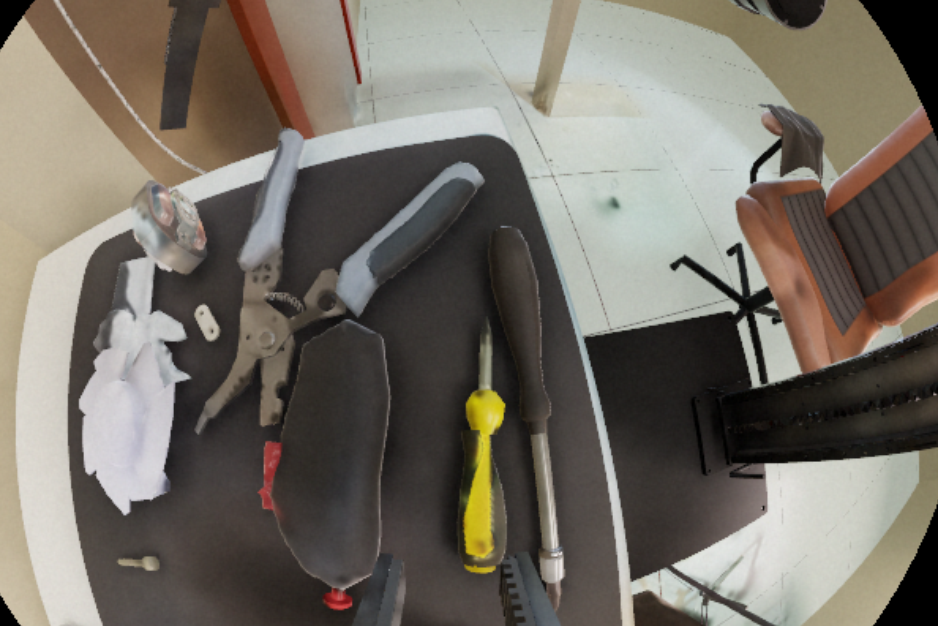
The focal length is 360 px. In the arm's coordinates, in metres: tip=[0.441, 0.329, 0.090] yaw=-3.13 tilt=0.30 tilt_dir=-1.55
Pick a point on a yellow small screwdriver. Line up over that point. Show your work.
Yellow small screwdriver: at (477, 555)
Spot straight below the gripper: (451, 518)
Offset right in the picture ~ 0.010 m
Offset up in the picture ~ -0.012 m
Picture right, in the arm's axes = (cos(yaw), sin(yaw)) = (cos(-3.13), sin(-3.13)) = (-1.000, -0.012)
Picture up, in the arm's axes = (-sin(yaw), cos(yaw)) = (0.012, -1.000)
Move = offset right * picture right + offset up * picture up = 0.010 * (-1.000, -0.012) + (-0.012) * (0.012, -1.000) = (-0.010, 0.012) m
New position = tip + move = (0.441, 0.329) + (-0.010, 0.012) = (0.431, 0.341) m
Distance to move = sqrt((-0.010)**2 + 0.012**2) = 0.016 m
Lined up before moving (within 0.02 m)? 0.016 < 0.02, so yes
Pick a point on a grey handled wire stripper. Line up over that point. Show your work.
Grey handled wire stripper: at (360, 280)
Spot straight below the gripper: (451, 518)
Offset right in the picture ~ -0.043 m
Offset up in the picture ~ 0.109 m
Picture right, in the arm's axes = (cos(yaw), sin(yaw)) = (cos(-3.13), sin(-3.13)) = (-1.000, -0.012)
Picture up, in the arm's axes = (-sin(yaw), cos(yaw)) = (0.012, -1.000)
Move = offset right * picture right + offset up * picture up = -0.043 * (-1.000, -0.012) + 0.109 * (0.012, -1.000) = (0.044, -0.108) m
New position = tip + move = (0.441, 0.329) + (0.044, -0.108) = (0.485, 0.221) m
Distance to move = sqrt(0.044**2 + (-0.108)**2) = 0.117 m
Lined up before moving (within 0.02 m)? 0.117 >= 0.02, so no
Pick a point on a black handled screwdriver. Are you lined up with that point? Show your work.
Black handled screwdriver: at (510, 253)
Spot straight below the gripper: (451, 518)
Offset right in the picture ~ 0.026 m
Offset up in the picture ~ 0.119 m
Picture right, in the arm's axes = (cos(yaw), sin(yaw)) = (cos(-3.13), sin(-3.13)) = (-1.000, -0.012)
Picture up, in the arm's axes = (-sin(yaw), cos(yaw)) = (0.012, -1.000)
Move = offset right * picture right + offset up * picture up = 0.026 * (-1.000, -0.012) + 0.119 * (0.012, -1.000) = (-0.025, -0.119) m
New position = tip + move = (0.441, 0.329) + (-0.025, -0.119) = (0.416, 0.210) m
Distance to move = sqrt((-0.025)**2 + (-0.119)**2) = 0.122 m
Lined up (within 0.02 m)? 0.122 >= 0.02, so no
